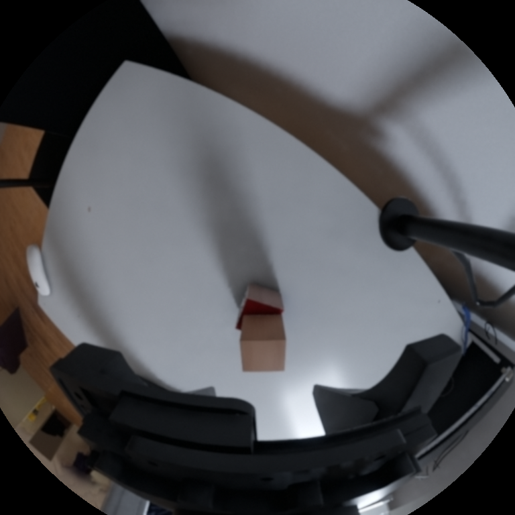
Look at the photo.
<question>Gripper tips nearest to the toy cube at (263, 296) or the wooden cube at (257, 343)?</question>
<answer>The wooden cube.</answer>
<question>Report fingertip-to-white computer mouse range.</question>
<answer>436 mm.</answer>
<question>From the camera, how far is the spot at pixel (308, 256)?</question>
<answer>229 mm.</answer>
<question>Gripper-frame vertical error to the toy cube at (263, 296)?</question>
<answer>41 mm up.</answer>
